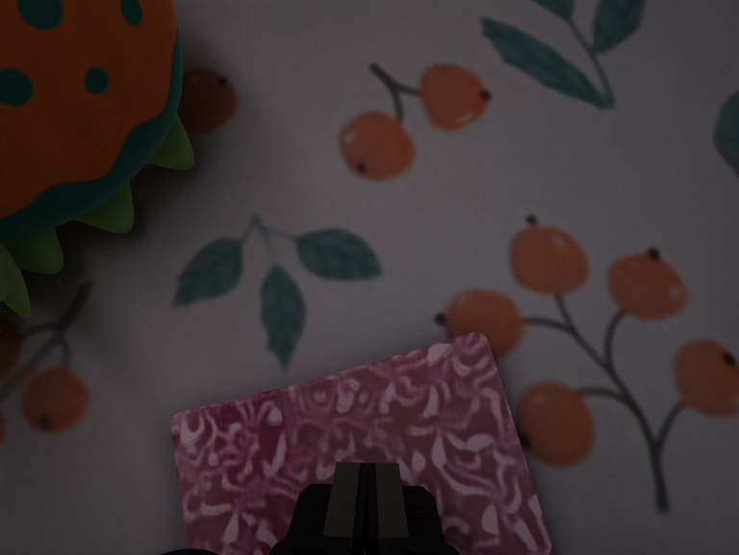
Tell me if the spot at pixel (138,170) is farther away than the spot at pixel (339,527). Yes or no?
Answer: yes
So how far away from us is the spot at pixel (71,484) in this picture?
Answer: about 0.185 m
Checking: how far is the spot at pixel (413,240) from my camera right now?
Answer: about 0.202 m
